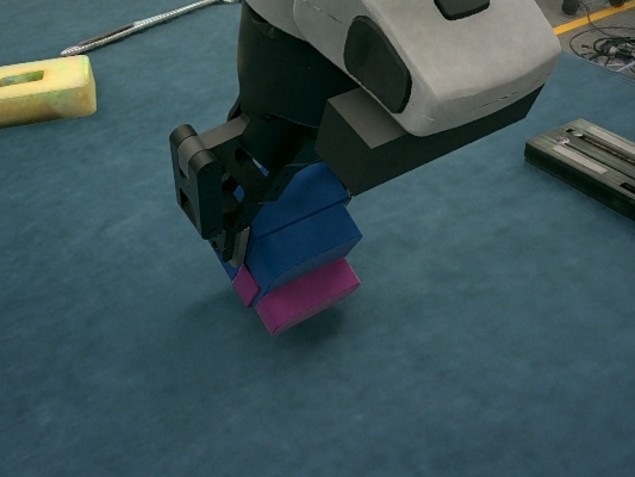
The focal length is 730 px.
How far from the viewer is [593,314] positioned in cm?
43.5

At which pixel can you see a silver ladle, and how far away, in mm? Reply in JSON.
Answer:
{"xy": [98, 42], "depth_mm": 778}

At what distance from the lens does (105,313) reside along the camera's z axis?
454mm

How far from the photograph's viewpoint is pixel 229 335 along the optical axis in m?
0.43

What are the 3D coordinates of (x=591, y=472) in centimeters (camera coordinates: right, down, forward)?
(13.2, 11.3, 35.2)

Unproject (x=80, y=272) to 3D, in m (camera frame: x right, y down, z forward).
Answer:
(-0.160, 0.023, 0.486)

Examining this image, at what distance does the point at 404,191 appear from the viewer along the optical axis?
0.55m

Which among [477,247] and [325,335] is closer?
[325,335]

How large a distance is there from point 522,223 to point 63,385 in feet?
1.04

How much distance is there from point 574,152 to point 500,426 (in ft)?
0.83

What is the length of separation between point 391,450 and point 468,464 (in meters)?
0.04

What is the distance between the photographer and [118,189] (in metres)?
0.56

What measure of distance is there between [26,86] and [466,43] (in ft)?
1.71

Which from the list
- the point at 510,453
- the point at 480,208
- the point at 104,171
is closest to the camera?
the point at 510,453

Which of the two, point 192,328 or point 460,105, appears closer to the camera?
point 460,105

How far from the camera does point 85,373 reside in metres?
0.41

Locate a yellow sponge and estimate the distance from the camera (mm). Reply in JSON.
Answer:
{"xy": [53, 80], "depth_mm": 654}

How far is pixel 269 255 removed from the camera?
1.246ft

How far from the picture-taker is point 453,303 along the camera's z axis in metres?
0.45
